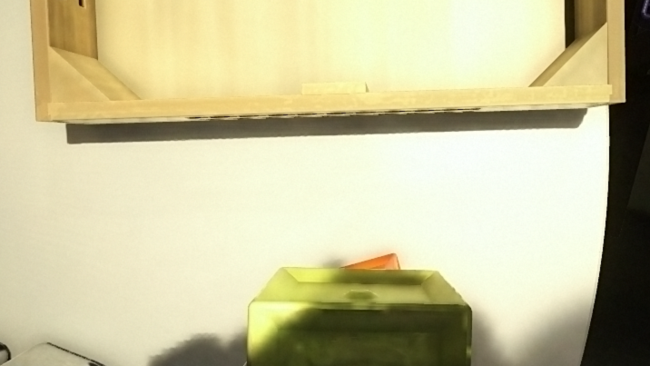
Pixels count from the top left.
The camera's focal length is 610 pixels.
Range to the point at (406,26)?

0.325 metres

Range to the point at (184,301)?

0.354 metres

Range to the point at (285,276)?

0.188 metres

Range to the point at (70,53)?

0.314 metres

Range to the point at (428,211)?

0.336 metres

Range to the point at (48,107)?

0.299 metres

